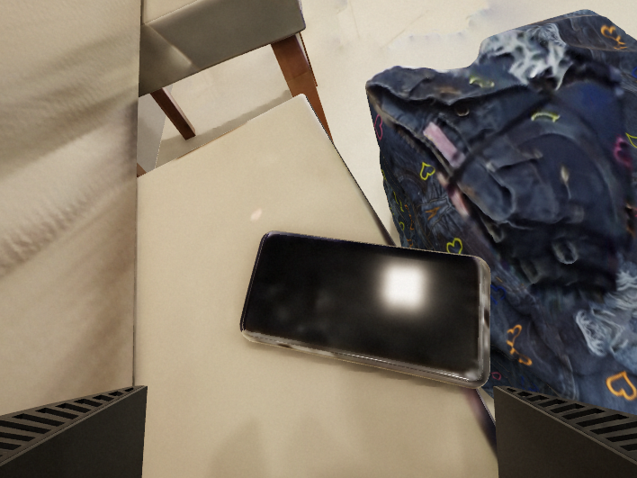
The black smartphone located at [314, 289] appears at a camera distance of 25cm.
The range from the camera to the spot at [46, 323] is 23cm.
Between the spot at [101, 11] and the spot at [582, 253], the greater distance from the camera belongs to the spot at [101, 11].
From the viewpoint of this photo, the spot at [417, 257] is 25cm away.
